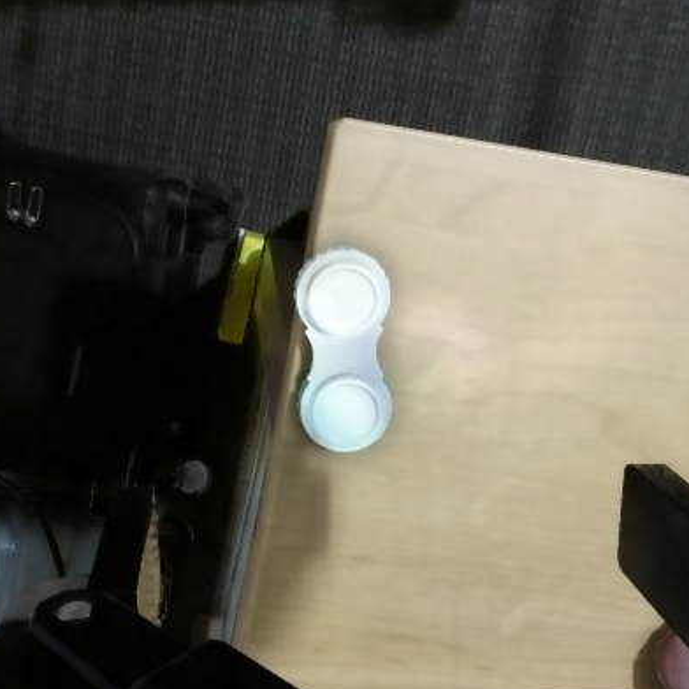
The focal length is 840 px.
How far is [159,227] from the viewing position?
32.29 inches

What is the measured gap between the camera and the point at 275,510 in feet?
0.987

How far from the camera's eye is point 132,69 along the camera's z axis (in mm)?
973

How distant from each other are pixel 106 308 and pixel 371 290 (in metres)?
0.575

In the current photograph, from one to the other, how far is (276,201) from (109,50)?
0.268 meters

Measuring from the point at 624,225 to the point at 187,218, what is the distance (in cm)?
64.7

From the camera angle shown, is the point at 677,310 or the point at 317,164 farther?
the point at 317,164

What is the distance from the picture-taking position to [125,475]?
35.95 inches

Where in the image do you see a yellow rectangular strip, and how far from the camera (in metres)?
(243,301), 1.010 metres

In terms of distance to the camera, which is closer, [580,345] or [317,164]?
[580,345]

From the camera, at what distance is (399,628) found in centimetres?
31.7

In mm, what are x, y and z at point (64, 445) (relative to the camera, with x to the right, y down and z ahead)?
(-278, 101, 812)

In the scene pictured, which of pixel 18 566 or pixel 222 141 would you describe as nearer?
pixel 18 566

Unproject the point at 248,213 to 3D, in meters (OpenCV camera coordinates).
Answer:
(-0.119, -0.163, 1.030)

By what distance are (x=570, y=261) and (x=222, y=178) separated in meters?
0.780

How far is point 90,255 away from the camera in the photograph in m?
0.785

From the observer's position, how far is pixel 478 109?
103.2cm

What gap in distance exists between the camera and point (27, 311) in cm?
78.5
